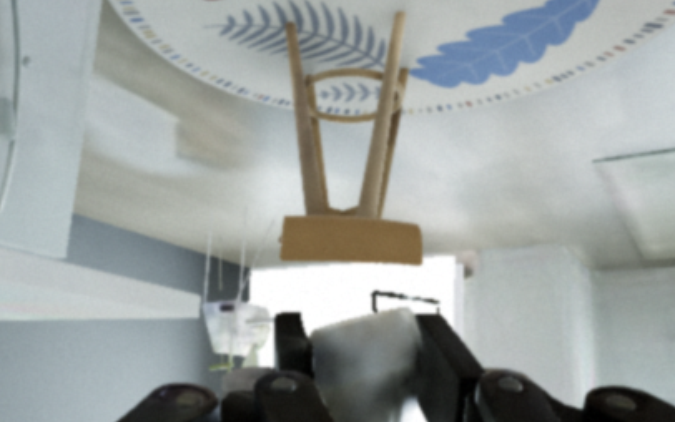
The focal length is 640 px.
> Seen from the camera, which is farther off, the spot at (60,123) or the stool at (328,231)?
stool at (328,231)
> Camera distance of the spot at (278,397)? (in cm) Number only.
11.6
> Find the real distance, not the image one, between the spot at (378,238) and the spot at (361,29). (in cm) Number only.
63.7
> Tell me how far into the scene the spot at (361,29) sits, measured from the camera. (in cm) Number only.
187.1
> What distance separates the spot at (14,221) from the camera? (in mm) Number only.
681
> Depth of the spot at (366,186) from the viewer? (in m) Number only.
1.729
